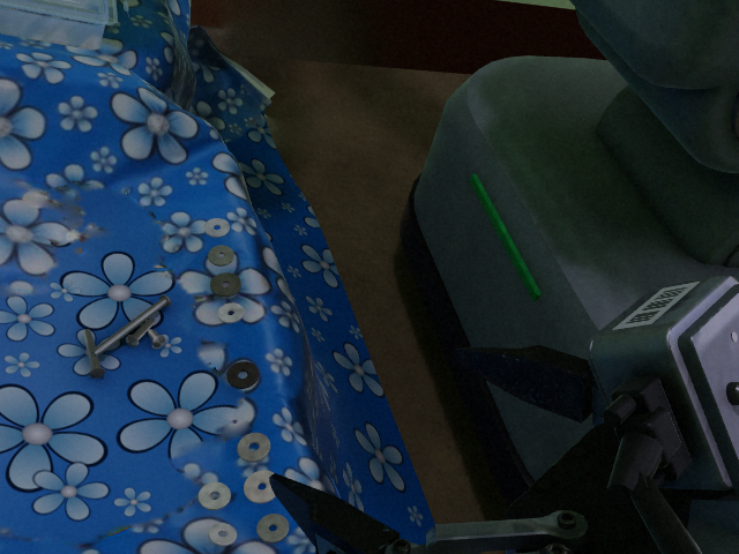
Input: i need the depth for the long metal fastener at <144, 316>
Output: 46.7 cm
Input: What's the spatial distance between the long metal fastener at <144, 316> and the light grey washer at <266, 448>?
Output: 11.7 cm
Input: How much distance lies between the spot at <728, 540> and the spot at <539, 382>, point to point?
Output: 12.3 cm
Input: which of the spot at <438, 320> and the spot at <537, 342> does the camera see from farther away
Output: the spot at <438, 320>
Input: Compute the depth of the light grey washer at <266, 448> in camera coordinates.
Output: 41.7 cm
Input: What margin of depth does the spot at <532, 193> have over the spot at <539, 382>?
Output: 36.9 cm
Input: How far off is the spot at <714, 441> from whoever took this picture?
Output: 17.7 cm
